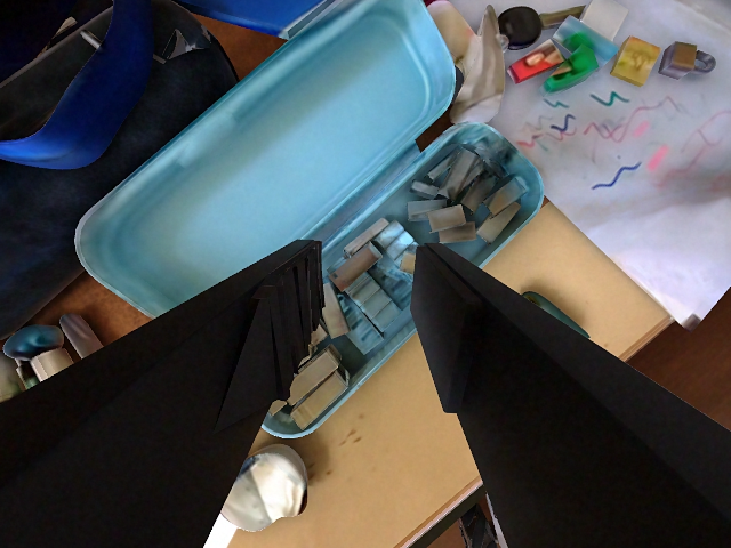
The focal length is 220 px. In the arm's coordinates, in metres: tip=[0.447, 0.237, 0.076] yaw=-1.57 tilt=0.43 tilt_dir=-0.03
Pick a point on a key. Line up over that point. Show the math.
Key: at (528, 30)
Going straight down, the gripper lands at: (367, 282)
Gap right in the image ≈ 0.107 m
Gap up in the image ≈ 0.179 m
Image right, in the arm's axes = (cos(yaw), sin(yaw)) = (cos(-1.57), sin(-1.57)) = (0.001, -1.000)
Image up, in the arm's axes = (-sin(yaw), cos(yaw)) = (1.000, 0.001)
Move = gap right · image right + gap up · image up = 0.107 · (0.001, -1.000) + 0.179 · (1.000, 0.001) = (0.179, -0.107) m
New position = tip + move = (0.447, 0.237) + (0.179, -0.107) = (0.626, 0.130) m
Length of the move = √(0.179² + (-0.107)²) = 0.209 m
Lined up before the move (within 0.02 m)? 0.209 ≥ 0.02, so no
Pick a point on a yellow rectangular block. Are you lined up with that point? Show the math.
Yellow rectangular block: at (636, 57)
Going straight down, the gripper lands at: (367, 282)
Gap right in the image ≈ 0.184 m
Gap up in the image ≈ 0.163 m
Image right, in the arm's axes = (cos(yaw), sin(yaw)) = (cos(-1.57), sin(-1.57)) = (0.001, -1.000)
Image up, in the arm's axes = (-sin(yaw), cos(yaw)) = (1.000, 0.001)
Move = gap right · image right + gap up · image up = 0.184 · (0.001, -1.000) + 0.163 · (1.000, 0.001) = (0.163, -0.184) m
New position = tip + move = (0.447, 0.237) + (0.163, -0.184) = (0.610, 0.053) m
Length of the move = √(0.163² + (-0.184)²) = 0.246 m
Lined up (within 0.02 m)? 0.246 ≥ 0.02, so no
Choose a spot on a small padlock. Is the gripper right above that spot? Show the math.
Small padlock: at (676, 63)
Going straight down, the gripper lands at: (367, 282)
Gap right in the image ≈ 0.207 m
Gap up in the image ≈ 0.156 m
Image right, in the arm's axes = (cos(yaw), sin(yaw)) = (cos(-1.57), sin(-1.57)) = (0.001, -1.000)
Image up, in the arm's axes = (-sin(yaw), cos(yaw)) = (1.000, 0.001)
Move = gap right · image right + gap up · image up = 0.207 · (0.001, -1.000) + 0.156 · (1.000, 0.001) = (0.156, -0.207) m
New position = tip + move = (0.447, 0.237) + (0.156, -0.207) = (0.603, 0.030) m
Length of the move = √(0.156² + (-0.207)²) = 0.259 m
Lined up (within 0.02 m)? 0.259 ≥ 0.02, so no
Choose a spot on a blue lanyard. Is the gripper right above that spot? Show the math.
Blue lanyard: at (101, 80)
Going straight down, the gripper lands at: (367, 282)
Gap right in the image ≈ -0.105 m
Gap up in the image ≈ 0.073 m
Image right, in the arm's axes = (cos(yaw), sin(yaw)) = (cos(-1.57), sin(-1.57)) = (0.001, -1.000)
Image up, in the arm's axes = (-sin(yaw), cos(yaw)) = (1.000, 0.001)
Move = gap right · image right + gap up · image up = -0.105 · (0.001, -1.000) + 0.073 · (1.000, 0.001) = (0.073, 0.105) m
New position = tip + move = (0.447, 0.237) + (0.073, 0.105) = (0.520, 0.342) m
Length of the move = √(0.073² + 0.105²) = 0.128 m
Lined up (within 0.02 m)? 0.128 ≥ 0.02, so no
